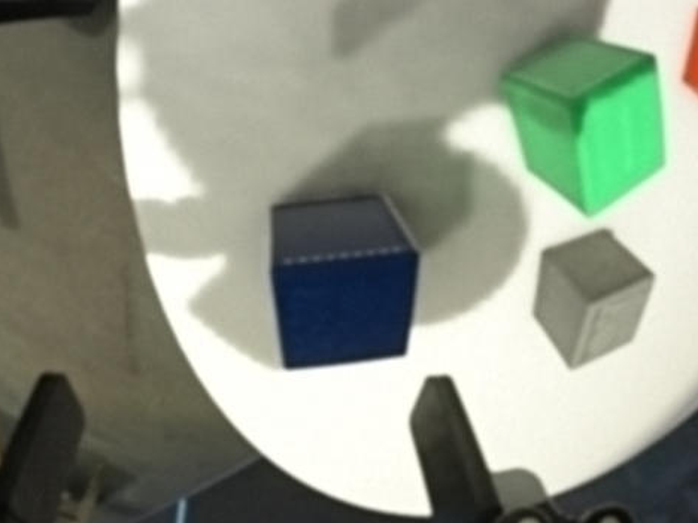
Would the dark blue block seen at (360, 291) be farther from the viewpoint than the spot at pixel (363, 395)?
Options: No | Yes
No
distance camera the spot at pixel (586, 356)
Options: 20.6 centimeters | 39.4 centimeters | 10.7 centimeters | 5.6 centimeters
20.6 centimeters
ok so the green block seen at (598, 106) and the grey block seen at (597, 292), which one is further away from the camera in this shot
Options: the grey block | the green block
the grey block
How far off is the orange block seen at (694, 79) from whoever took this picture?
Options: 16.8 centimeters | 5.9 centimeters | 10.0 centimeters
16.8 centimeters
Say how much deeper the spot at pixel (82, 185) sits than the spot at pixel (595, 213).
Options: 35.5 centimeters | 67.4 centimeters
67.4 centimeters
